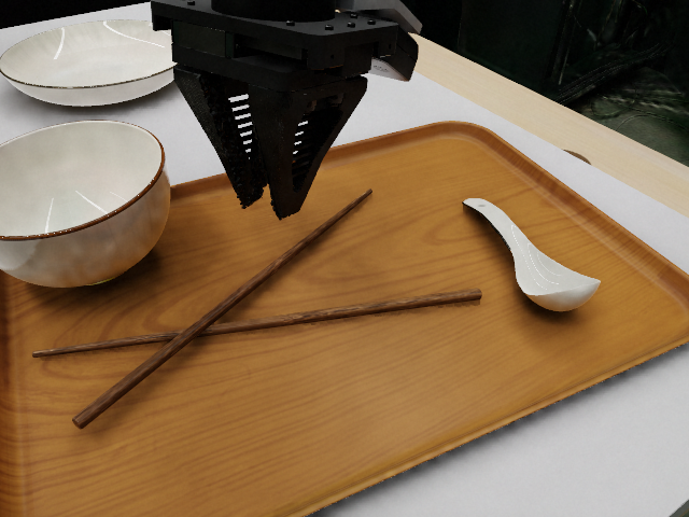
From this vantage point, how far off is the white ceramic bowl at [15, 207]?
0.369 metres
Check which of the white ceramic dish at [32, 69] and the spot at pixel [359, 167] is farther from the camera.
the white ceramic dish at [32, 69]
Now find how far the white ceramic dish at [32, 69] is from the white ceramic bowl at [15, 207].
0.284 metres
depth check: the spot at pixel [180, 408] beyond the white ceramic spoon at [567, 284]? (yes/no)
no
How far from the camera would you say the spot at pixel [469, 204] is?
0.410 metres
